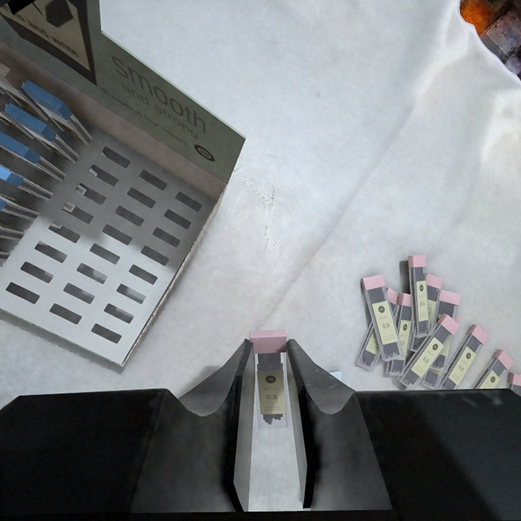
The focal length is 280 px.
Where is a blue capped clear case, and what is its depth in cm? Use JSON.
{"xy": [48, 140], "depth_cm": 14.6}
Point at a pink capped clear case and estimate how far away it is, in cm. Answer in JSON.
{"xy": [423, 357], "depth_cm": 25.1}
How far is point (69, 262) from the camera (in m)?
0.173
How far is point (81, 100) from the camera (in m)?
0.148
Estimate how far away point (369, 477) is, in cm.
3.2
